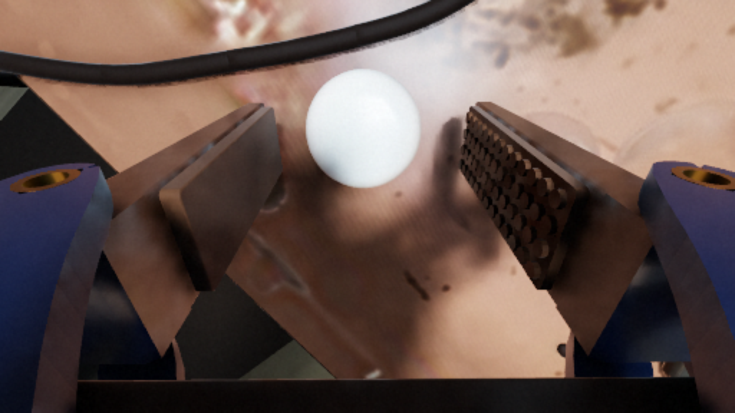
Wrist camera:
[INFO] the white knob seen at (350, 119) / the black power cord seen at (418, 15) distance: 3.9 centimetres
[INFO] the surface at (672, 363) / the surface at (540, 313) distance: 6.3 centimetres
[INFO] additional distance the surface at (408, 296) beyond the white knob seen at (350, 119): 3.8 centimetres
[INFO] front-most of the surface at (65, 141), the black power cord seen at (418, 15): the black power cord seen at (418, 15)
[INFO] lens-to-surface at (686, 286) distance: 2.4 centimetres
